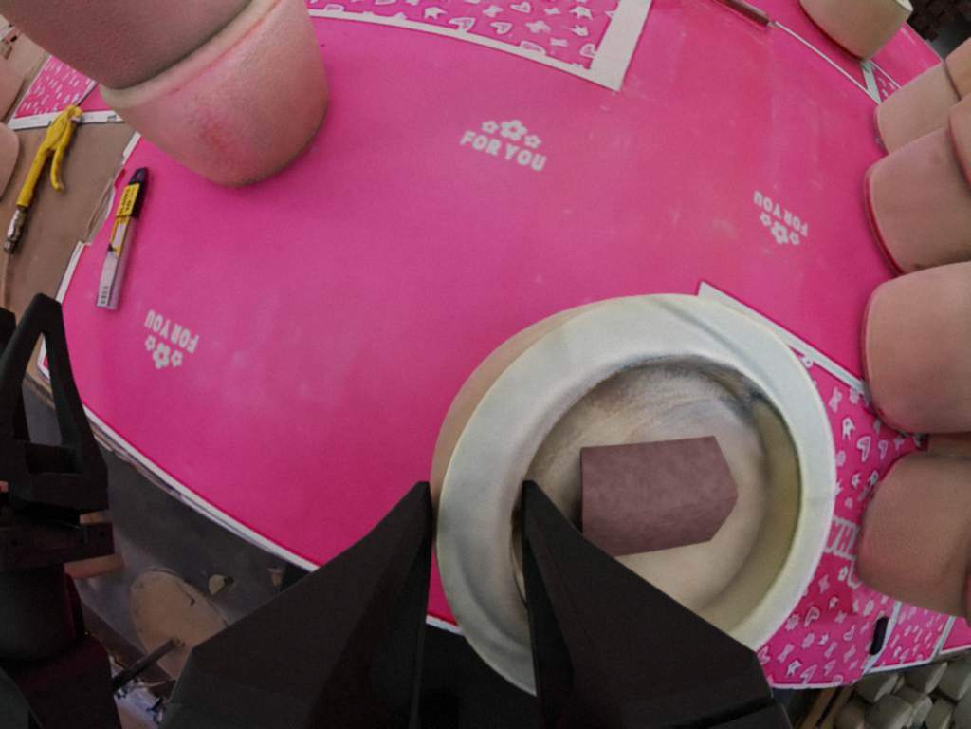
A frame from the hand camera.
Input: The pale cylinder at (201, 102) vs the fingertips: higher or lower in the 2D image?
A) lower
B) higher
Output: B)
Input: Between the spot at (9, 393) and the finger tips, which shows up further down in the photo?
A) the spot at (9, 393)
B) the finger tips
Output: B)
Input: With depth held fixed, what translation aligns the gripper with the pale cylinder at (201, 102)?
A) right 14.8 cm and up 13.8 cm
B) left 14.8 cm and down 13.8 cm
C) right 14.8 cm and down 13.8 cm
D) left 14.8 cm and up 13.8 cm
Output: D)
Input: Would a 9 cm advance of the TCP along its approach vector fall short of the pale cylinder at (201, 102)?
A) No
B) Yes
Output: B)
